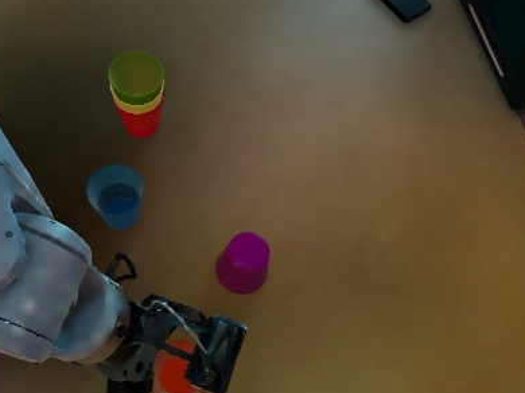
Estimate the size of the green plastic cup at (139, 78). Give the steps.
Actual size ≈ 7.7 cm
Endpoints: (109, 78), (162, 78)
Size in the image = 162 − 109 = 53 px
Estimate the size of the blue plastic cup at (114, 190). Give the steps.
Actual size ≈ 8.8 cm
Endpoints: (96, 172), (139, 215)
Size in the image = √((139 − 96)² + (215 − 172)²) = 61 px
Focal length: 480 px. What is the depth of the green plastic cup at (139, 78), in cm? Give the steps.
Distance = focal length × actual size / size in the image = 480 × 7.7 / 53 = 69.7 cm
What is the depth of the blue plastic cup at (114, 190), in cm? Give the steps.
Distance = focal length × actual size / size in the image = 480 × 8.8 / 61 = 69.2 cm
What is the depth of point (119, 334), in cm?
42.1
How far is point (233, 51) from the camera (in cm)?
85.4
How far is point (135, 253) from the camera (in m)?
0.720
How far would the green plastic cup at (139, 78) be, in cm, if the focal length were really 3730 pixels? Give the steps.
Distance = focal length × actual size / size in the image = 3730 × 7.7 / 53 = 541.9 cm
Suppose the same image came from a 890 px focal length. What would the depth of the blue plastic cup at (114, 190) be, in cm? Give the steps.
Distance = focal length × actual size / size in the image = 890 × 8.8 / 61 = 128.4 cm
